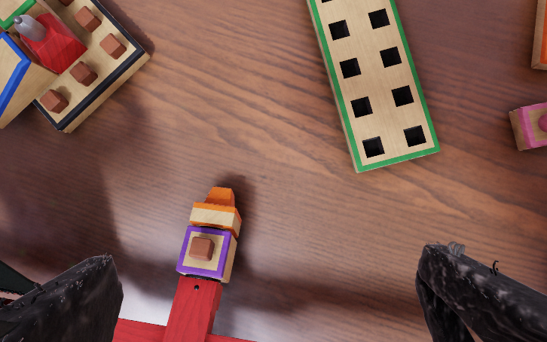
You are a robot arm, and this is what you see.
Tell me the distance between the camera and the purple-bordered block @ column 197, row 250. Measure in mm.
The image puts the purple-bordered block @ column 197, row 250 at a depth of 214 millimetres.
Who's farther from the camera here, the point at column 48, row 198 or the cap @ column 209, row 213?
As for the point at column 48, row 198 and the cap @ column 209, row 213, the farther away is the point at column 48, row 198.
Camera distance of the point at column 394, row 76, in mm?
Seen from the camera, the point at column 394, row 76 lies at a depth of 255 millimetres.
